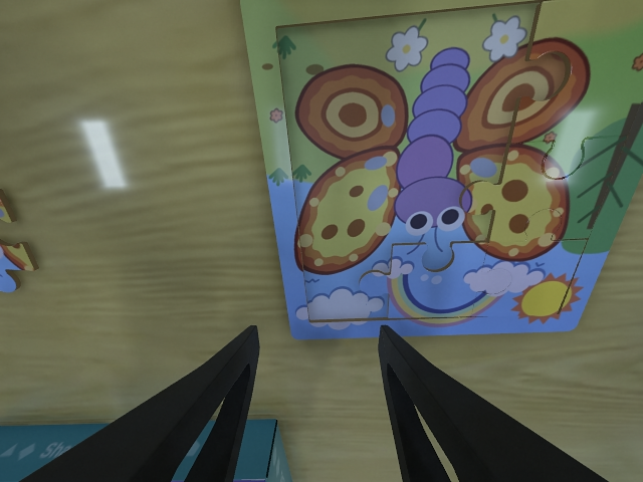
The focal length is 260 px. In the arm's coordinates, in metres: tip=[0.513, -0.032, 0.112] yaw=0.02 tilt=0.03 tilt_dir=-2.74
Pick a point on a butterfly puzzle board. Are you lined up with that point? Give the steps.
Butterfly puzzle board: pixel (369, 74)
Going straight down, the gripper lands at: (320, 300)
Error right in the picture ≈ 0.018 m
Error up in the picture ≈ 0.101 m
Picture right, in the arm's axes = (cos(yaw), sin(yaw)) = (cos(0.02), sin(0.02)) = (1.000, 0.020)
Picture up, in the arm's axes = (-sin(yaw), cos(yaw)) = (-0.020, 1.000)
Move = error right * picture right + error up * picture up = 0.018 * (1.000, 0.020) + 0.101 * (-0.020, 1.000) = (0.016, 0.101) m
Target = tip + move = (0.513, -0.032) + (0.016, 0.101) = (0.529, 0.069) m
Distance to move = sqrt(0.016^2 + 0.101^2) = 0.102 m
Lined up (within 0.02 m)? 0.102 >= 0.02, so no
